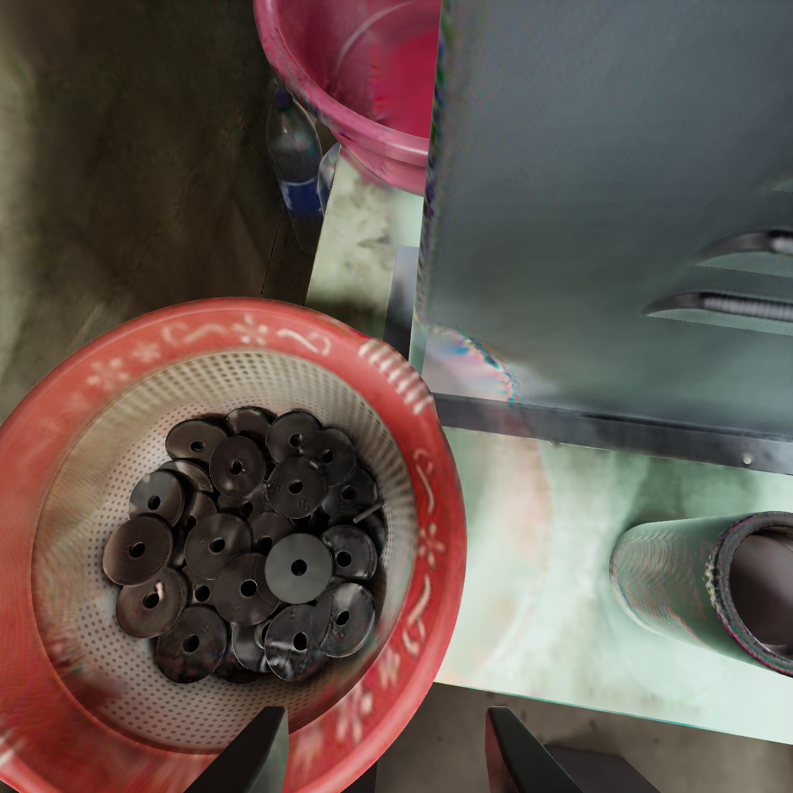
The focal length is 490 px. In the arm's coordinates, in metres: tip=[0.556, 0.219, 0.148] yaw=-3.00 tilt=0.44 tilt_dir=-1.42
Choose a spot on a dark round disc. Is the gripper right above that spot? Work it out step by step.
Dark round disc: pixel (306, 473)
Where the gripper would land: (391, 643)
Error right in the picture ≈ -0.043 m
Error up in the picture ≈ 0.070 m
Picture right, in the arm's axes = (cos(yaw), sin(yaw)) = (cos(-3.00), sin(-3.00)) = (-0.990, -0.141)
Picture up, in the arm's axes = (-sin(yaw), cos(yaw)) = (0.141, -0.990)
Move = error right × picture right + error up × picture up = -0.043 × (-0.990, -0.141) + 0.070 × (0.141, -0.990) = (0.052, -0.063) m
Goal = tip + move = (0.556, 0.219) + (0.052, -0.063) = (0.608, 0.156) m
Distance to move = √(0.052² + (-0.063)²) = 0.082 m
Lined up (within 0.02 m)? 0.082 ≥ 0.02, so no
